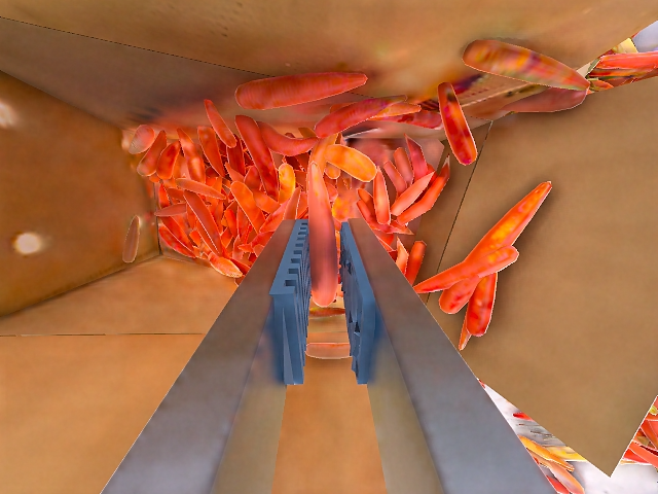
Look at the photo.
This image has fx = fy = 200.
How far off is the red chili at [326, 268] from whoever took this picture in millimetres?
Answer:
Roughly 70 mm
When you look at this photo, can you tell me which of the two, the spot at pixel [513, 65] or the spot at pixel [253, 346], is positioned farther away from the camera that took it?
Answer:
The spot at pixel [513, 65]
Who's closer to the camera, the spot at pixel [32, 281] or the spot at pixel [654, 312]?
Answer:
The spot at pixel [654, 312]
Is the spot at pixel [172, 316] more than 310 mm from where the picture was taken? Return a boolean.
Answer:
False
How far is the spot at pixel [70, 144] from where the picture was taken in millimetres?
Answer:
Roughly 149 mm
